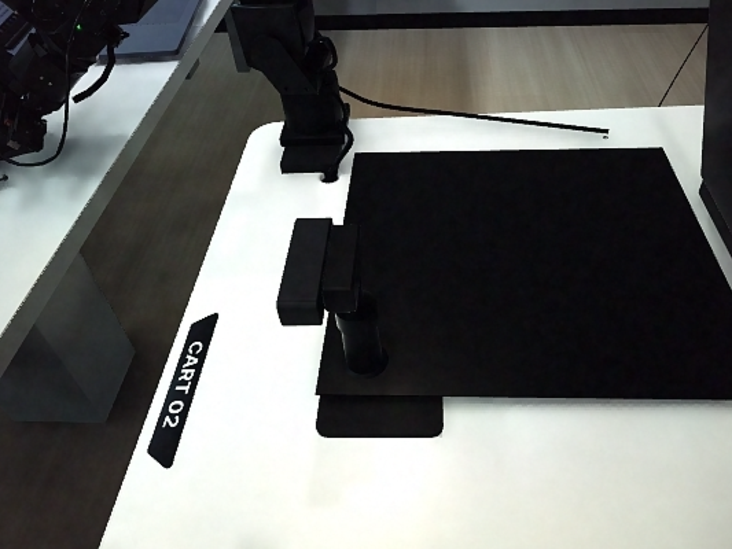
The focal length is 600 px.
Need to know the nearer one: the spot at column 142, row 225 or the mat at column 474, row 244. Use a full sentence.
Comparing the spot at column 142, row 225 with the mat at column 474, row 244, the nearer to the camera is the mat at column 474, row 244.

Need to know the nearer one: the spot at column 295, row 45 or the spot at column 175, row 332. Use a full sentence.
Comparing the spot at column 295, row 45 with the spot at column 175, row 332, the nearer to the camera is the spot at column 295, row 45.

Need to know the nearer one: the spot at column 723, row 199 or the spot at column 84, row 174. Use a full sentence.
Comparing the spot at column 723, row 199 with the spot at column 84, row 174, the nearer to the camera is the spot at column 723, row 199.

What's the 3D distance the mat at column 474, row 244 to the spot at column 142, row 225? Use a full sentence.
The distance of the mat at column 474, row 244 from the spot at column 142, row 225 is about 145.7 cm.

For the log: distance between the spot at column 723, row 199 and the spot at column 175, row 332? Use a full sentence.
A string stretched from the spot at column 723, row 199 to the spot at column 175, row 332 would measure 125.6 cm.

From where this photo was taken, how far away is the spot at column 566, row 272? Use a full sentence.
The spot at column 566, row 272 lies at roughly 47.1 cm from the camera.

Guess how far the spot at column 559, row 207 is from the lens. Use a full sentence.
By my estimate, the spot at column 559, row 207 is 52.8 cm from the camera.

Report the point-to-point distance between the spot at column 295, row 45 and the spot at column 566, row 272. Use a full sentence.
A string stretched from the spot at column 295, row 45 to the spot at column 566, row 272 would measure 31.5 cm.

